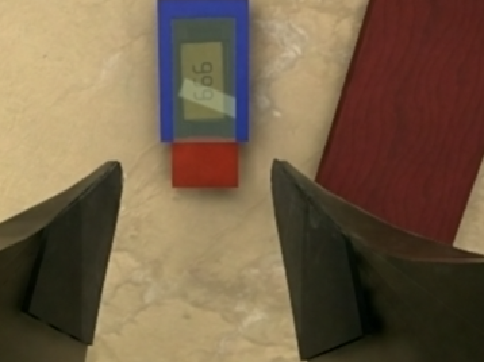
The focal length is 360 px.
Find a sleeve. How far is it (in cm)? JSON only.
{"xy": [204, 85], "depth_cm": 18.1}
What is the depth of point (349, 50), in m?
0.201
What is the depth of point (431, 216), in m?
0.199
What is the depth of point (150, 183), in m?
0.209
